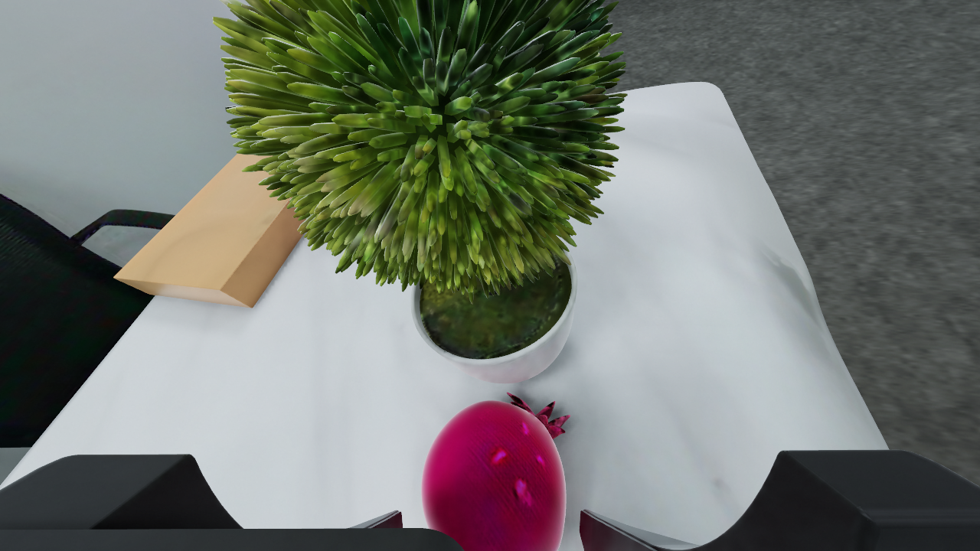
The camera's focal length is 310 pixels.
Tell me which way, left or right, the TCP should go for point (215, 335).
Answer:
left
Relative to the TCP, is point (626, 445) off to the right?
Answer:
yes
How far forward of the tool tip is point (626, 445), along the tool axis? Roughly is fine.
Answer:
approximately 0.06 meters
